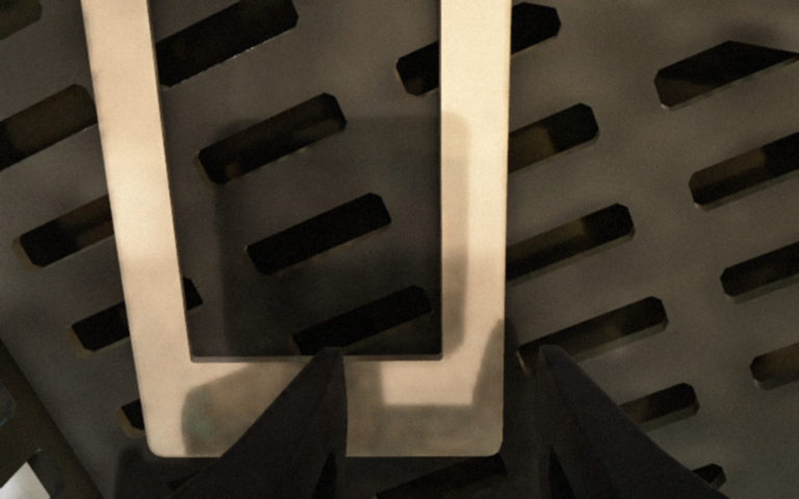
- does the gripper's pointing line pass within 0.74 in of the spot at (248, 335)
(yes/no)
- No
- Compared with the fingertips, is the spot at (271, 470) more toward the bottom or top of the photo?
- Bottom
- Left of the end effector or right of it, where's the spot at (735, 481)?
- Right
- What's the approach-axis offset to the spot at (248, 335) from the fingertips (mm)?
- 30 mm
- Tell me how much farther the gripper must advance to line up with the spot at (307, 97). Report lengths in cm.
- 4.2 cm
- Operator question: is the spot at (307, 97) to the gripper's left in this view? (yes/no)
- Yes
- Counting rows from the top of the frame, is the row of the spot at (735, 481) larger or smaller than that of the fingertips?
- Larger
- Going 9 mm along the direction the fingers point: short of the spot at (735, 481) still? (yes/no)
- Yes
